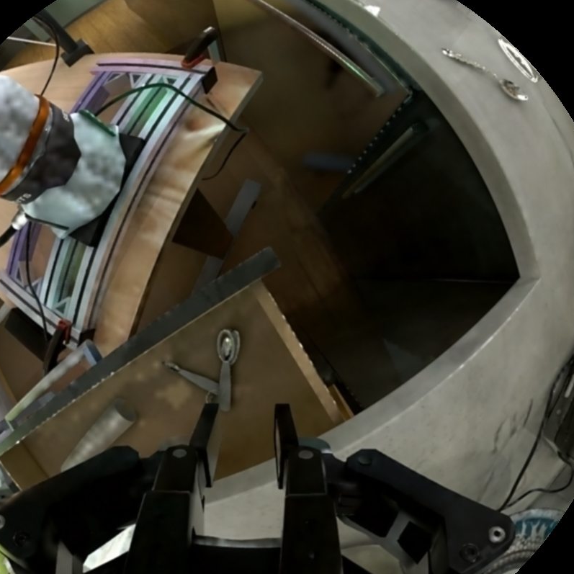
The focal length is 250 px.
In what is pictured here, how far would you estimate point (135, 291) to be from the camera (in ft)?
1.085

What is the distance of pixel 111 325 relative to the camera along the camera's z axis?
1.076ft

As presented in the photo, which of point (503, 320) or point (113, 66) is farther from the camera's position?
point (113, 66)

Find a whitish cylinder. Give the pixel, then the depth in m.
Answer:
(91, 444), 0.283 m

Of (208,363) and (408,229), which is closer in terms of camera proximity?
(208,363)

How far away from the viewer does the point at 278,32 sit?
32.7 centimetres

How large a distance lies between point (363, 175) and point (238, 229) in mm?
652

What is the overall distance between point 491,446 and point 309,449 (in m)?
0.322

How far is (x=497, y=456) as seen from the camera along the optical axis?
207mm

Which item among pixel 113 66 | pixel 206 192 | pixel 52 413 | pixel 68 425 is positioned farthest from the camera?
pixel 206 192

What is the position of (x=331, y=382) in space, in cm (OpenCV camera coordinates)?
(7.2, 14.8, 37.4)

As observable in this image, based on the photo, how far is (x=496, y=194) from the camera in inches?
8.73

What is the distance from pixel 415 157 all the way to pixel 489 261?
191mm

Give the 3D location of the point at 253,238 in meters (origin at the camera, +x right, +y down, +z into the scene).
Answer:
(-0.142, -0.208, 1.072)

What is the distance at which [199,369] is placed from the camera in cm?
33.7

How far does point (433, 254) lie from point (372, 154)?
220mm

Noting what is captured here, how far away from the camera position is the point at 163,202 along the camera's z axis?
0.330 meters

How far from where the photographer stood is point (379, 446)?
18.6cm
